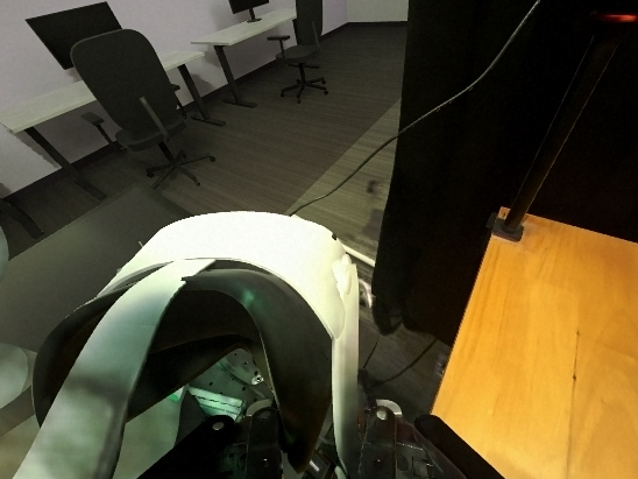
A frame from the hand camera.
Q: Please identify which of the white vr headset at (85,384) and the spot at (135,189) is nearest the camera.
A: The white vr headset at (85,384).
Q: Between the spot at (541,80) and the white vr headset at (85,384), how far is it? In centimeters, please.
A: 62cm.
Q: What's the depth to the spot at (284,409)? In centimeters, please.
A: 12cm.
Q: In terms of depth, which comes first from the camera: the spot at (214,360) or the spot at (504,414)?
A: The spot at (214,360).
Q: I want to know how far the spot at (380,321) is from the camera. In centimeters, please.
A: 132cm.
